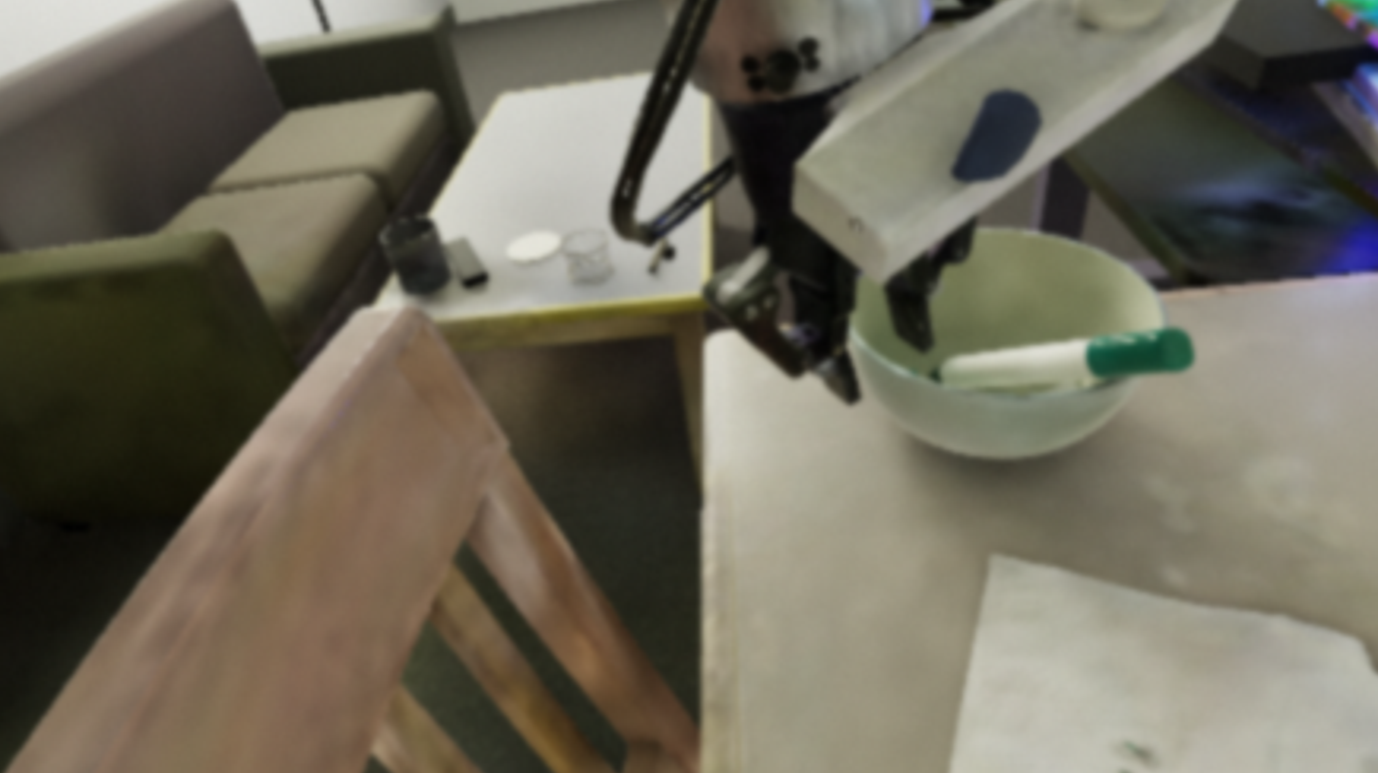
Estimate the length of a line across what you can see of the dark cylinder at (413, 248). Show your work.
True size ~ 13.7 cm
Edge pixels: (404, 219), (429, 294)
Size in pixels = sqrt((429 - 404)**2 + (294 - 219)**2) = 79 px
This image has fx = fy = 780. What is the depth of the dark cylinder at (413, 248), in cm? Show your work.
Distance from the camera = focal length * true size / size in pixels = 780 * 13.7 / 79 = 135.3 cm
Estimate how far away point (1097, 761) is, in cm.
29.0
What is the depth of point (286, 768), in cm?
26.0
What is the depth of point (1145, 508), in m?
0.376
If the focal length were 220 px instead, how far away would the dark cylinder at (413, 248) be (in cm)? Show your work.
Distance from the camera = focal length * true size / size in pixels = 220 * 13.7 / 79 = 38.2 cm
